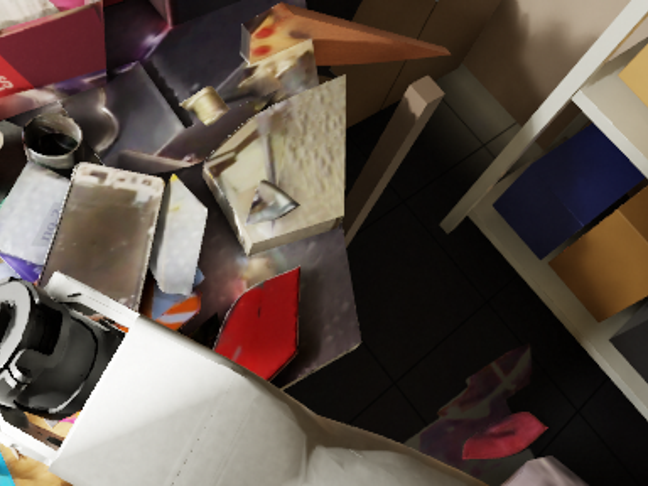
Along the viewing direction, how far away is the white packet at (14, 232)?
59.2cm

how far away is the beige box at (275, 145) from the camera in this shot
72.4cm

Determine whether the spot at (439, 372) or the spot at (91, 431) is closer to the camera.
The spot at (91, 431)

